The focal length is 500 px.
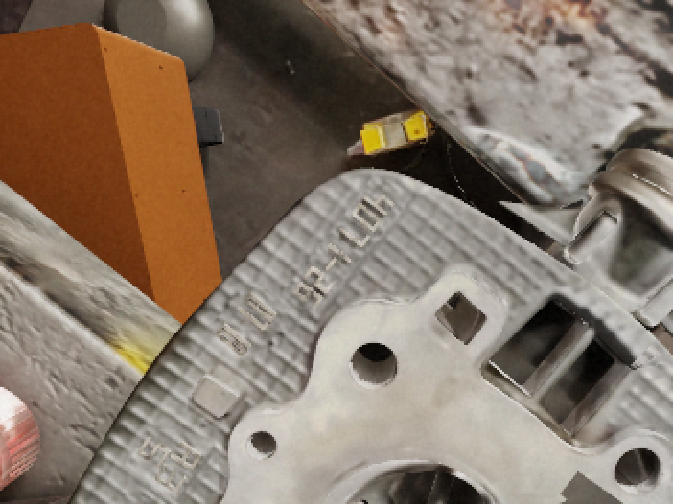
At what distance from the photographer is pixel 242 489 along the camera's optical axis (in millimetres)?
126

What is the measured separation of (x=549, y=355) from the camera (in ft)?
0.42

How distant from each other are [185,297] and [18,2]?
1.852ft

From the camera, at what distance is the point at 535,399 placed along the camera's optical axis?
121 mm

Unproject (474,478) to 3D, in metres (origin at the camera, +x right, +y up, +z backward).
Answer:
(0.036, -0.058, -0.120)

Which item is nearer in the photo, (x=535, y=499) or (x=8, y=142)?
(x=535, y=499)

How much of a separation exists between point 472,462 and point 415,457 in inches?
0.58

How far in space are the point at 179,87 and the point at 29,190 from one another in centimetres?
20.2

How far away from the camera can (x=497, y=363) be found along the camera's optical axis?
0.430 feet

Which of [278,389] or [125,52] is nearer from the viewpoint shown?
[278,389]

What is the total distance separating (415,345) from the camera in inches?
4.77

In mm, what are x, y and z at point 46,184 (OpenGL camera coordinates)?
(-287, 63, -545)

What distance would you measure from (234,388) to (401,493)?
0.187ft

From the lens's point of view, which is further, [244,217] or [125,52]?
[244,217]

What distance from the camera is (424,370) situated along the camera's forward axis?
12.1 cm

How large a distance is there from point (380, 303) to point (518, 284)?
3.5cm

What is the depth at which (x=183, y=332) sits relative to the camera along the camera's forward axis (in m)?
0.13

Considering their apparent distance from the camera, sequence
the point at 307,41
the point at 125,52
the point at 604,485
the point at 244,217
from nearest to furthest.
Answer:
1. the point at 604,485
2. the point at 125,52
3. the point at 307,41
4. the point at 244,217

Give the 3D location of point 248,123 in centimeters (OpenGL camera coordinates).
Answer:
(-12.9, 19.0, -81.1)

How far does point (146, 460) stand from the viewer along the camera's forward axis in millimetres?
133

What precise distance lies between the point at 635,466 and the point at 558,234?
0.07 meters

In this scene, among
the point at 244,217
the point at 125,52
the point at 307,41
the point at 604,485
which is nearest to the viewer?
the point at 604,485

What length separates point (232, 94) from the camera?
0.81m
